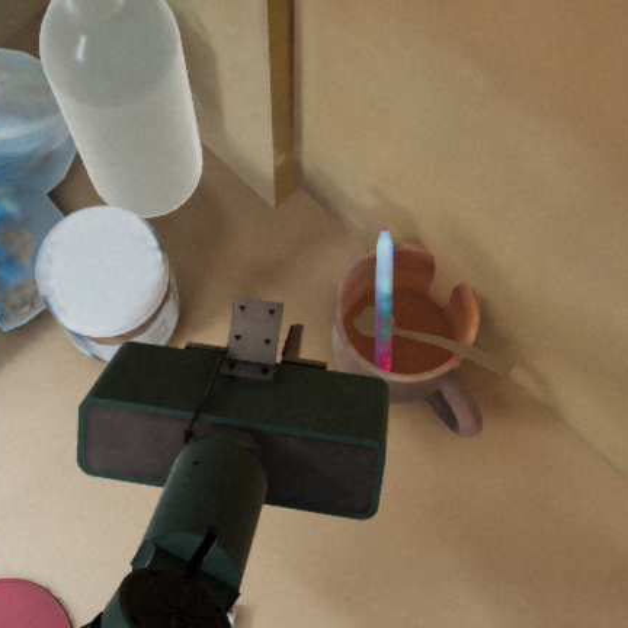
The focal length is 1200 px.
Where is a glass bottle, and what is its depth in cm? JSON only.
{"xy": [151, 137], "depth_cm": 75.4}
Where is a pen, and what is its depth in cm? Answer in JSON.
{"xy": [383, 324], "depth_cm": 79.5}
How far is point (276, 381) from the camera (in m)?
0.63
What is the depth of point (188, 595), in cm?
48.7
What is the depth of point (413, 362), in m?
0.83
